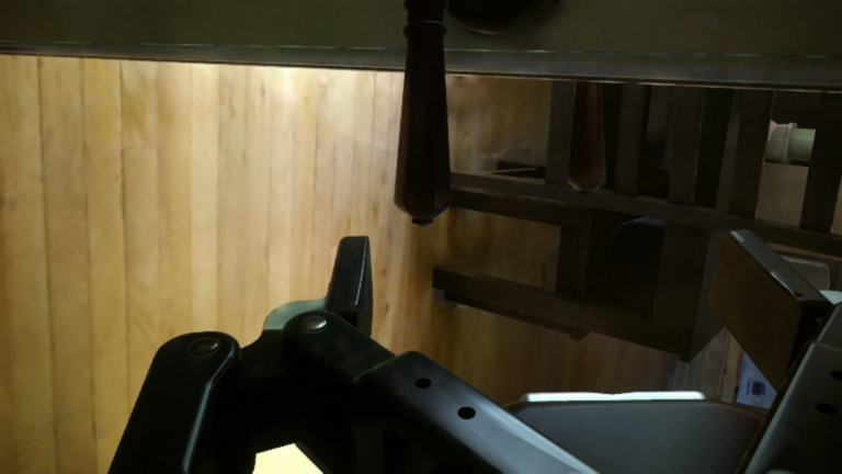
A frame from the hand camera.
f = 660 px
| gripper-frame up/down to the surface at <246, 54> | Up: 0.011 m. |
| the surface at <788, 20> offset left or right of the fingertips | Right: 0.087 m. |
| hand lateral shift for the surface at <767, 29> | Right: 0.083 m. |
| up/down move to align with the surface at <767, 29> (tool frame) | Up: 0.046 m. |
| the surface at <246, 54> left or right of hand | Left. |
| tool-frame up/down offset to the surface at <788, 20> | Up: 0.049 m. |
